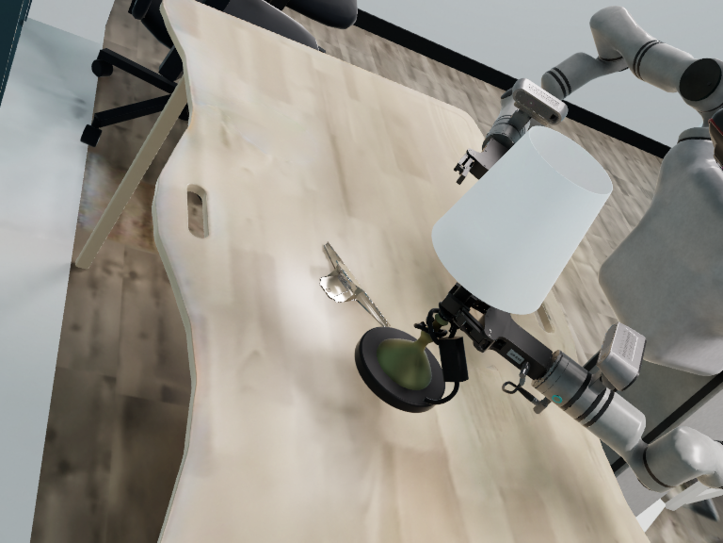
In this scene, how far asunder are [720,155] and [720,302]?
0.662 ft

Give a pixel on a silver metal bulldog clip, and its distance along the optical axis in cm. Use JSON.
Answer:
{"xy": [340, 293], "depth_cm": 127.9}

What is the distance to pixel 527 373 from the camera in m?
1.00

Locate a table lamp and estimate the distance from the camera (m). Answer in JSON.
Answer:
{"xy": [490, 259], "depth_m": 0.903}

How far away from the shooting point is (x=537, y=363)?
989 millimetres

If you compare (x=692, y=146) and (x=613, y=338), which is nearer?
(x=613, y=338)

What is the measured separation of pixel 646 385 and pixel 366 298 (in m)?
0.52

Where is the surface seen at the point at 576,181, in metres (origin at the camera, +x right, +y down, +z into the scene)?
(0.250, -0.105, 0.958)

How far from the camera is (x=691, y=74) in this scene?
1295 millimetres

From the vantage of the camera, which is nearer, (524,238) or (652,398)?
(524,238)

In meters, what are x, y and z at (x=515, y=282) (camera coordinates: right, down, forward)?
(0.170, 0.012, 0.910)

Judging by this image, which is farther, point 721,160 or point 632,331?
point 721,160

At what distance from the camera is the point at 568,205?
0.86 meters

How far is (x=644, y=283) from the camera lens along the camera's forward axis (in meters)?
1.24

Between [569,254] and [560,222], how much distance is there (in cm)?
5.8

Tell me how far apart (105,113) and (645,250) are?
1753mm

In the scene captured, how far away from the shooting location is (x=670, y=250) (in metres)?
1.21

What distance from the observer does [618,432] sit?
97.7 centimetres

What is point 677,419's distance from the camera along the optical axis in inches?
53.21

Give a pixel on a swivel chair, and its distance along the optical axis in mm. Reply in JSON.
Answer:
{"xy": [91, 138], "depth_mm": 2434}
